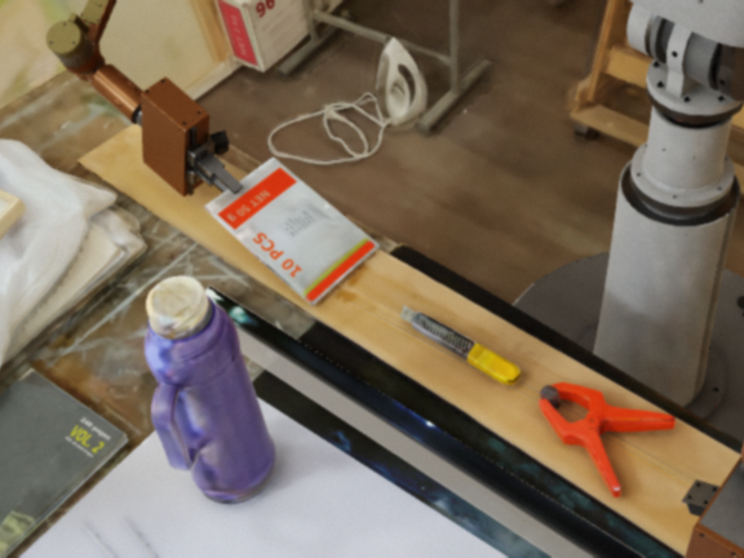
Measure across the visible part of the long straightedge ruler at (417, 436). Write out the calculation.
True size ≈ 5.2 cm
Edge pixels: (403, 459), (427, 421)
Apparent size = √((427 - 403)² + (459 - 421)²) = 45 px
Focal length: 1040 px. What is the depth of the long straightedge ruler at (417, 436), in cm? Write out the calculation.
Distance = focal length · true size / apparent size = 1040 · 5.2 / 45 = 120.2 cm
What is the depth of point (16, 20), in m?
2.372
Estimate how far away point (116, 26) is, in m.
2.583
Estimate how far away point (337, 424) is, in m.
1.234
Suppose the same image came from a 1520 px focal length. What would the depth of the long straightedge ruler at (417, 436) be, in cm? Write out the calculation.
Distance = focal length · true size / apparent size = 1520 · 5.2 / 45 = 175.6 cm
